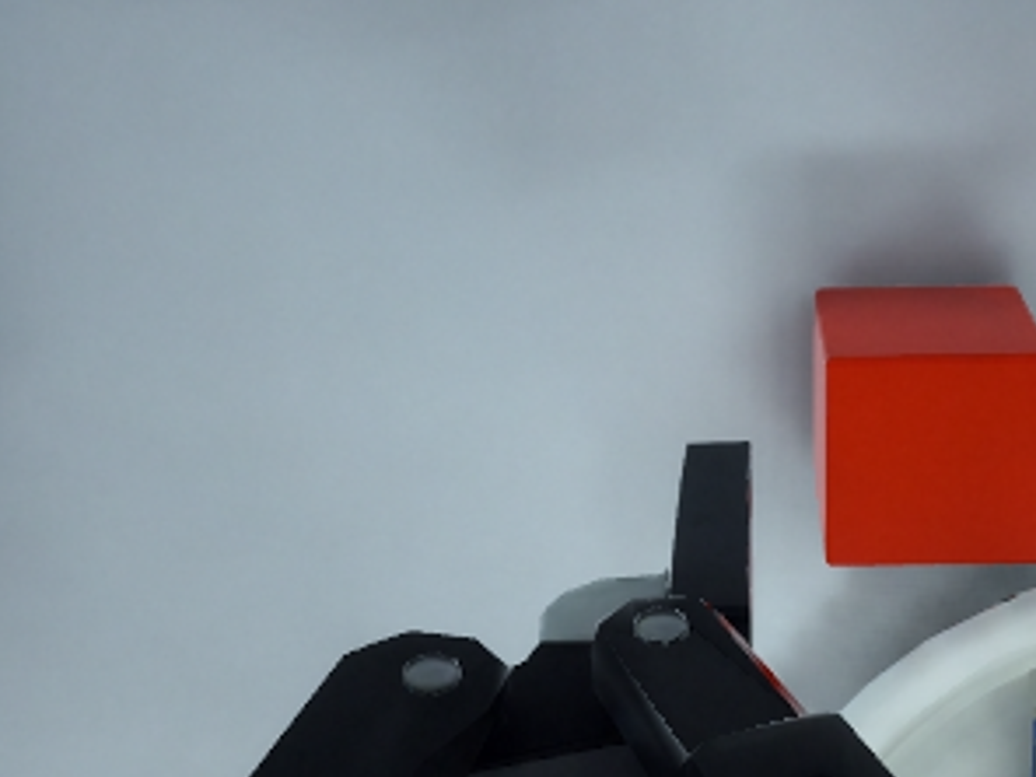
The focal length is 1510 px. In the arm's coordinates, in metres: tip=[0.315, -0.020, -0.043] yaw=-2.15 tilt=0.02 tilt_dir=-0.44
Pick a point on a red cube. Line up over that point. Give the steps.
Red cube: at (929, 362)
Where the gripper would land: (972, 430)
Gap right in the image ≈ -0.005 m
Gap up in the image ≈ 0.008 m
Image right, in the arm's axes = (cos(yaw), sin(yaw)) = (cos(-2.15), sin(-2.15)) = (-0.547, -0.837)
Image up, in the arm's axes = (-sin(yaw), cos(yaw)) = (0.837, -0.547)
Move = gap right × image right + gap up × image up = -0.005 × (-0.547, -0.837) + 0.008 × (0.837, -0.547) = (0.009, 0.000) m
Goal = tip + move = (0.315, -0.020) + (0.009, 0.000) = (0.324, -0.020) m
Length of the move = √(0.009² + 0.000²) = 0.009 m
Lined up to begin with (within 0.02 m)? 0.009 < 0.02, so yes
